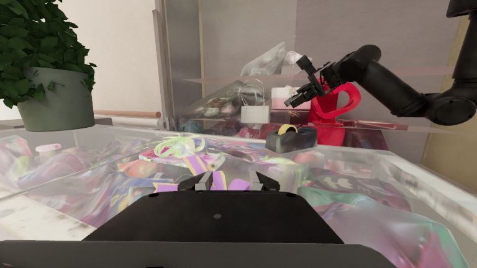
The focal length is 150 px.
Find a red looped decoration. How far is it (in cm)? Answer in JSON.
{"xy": [356, 94], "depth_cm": 90.2}
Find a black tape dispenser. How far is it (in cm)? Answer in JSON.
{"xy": [292, 141], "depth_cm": 38.6}
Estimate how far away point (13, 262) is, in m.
0.014
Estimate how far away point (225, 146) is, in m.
0.396
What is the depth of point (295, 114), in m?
1.012
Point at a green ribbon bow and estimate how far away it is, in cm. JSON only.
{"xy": [178, 151], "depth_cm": 29.2}
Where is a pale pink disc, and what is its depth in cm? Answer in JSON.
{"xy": [58, 146], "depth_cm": 40.0}
